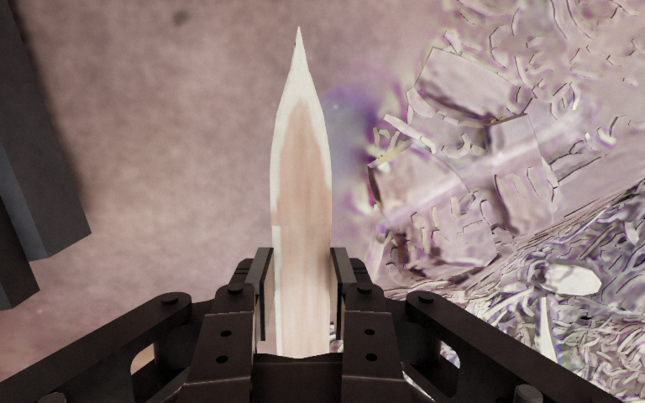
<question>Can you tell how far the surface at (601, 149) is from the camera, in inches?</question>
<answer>Approx. 9.5in.</answer>
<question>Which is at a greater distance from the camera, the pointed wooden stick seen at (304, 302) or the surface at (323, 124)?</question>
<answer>The pointed wooden stick seen at (304, 302).</answer>
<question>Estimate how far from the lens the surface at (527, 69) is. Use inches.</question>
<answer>Approx. 9.1in.</answer>
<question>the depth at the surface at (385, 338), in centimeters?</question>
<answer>Approx. 8.1cm.</answer>
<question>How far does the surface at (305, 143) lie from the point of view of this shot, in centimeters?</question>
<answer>Approx. 13.7cm.</answer>
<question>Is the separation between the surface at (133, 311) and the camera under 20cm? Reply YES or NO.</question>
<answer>YES.</answer>
